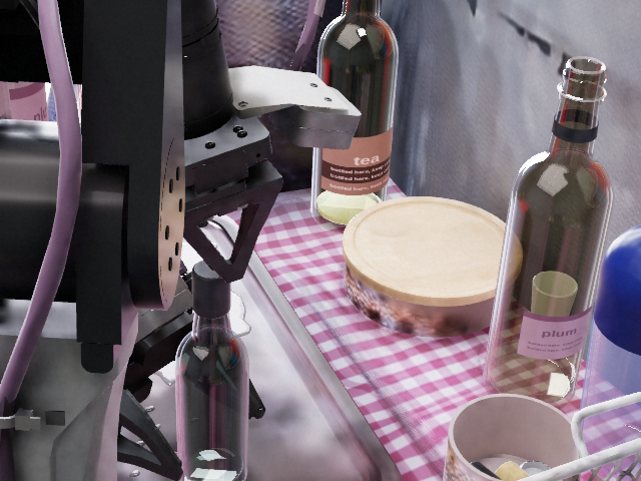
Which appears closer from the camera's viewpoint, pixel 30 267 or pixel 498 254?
pixel 30 267

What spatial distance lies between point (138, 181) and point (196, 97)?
271 millimetres

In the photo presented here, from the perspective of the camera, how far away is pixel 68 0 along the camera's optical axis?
40.2 cm

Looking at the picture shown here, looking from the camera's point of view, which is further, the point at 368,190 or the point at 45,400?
the point at 368,190

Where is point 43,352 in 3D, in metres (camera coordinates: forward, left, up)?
(0.399, 0.093, -0.037)

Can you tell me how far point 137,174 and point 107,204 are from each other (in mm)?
14

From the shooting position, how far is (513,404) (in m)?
0.857

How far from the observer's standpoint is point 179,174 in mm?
416

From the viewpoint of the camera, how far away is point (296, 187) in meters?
1.193

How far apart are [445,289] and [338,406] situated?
0.471 feet

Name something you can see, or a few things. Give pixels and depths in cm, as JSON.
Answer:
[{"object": "low round container", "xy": [447, 318], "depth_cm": 98.7}, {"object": "small bottle", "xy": [220, 433], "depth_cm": 78.7}, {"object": "white wire crate", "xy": [580, 445], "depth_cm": 71.6}]

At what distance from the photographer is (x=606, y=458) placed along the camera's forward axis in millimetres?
709

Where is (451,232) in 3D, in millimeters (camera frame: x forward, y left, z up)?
(1053, -116, 7)

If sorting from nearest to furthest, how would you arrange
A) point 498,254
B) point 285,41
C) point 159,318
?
1. point 159,318
2. point 498,254
3. point 285,41

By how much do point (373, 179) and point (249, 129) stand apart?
45.3cm

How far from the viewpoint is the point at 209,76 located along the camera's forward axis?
2.106ft

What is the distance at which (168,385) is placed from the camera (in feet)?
3.028

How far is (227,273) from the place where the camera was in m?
0.708
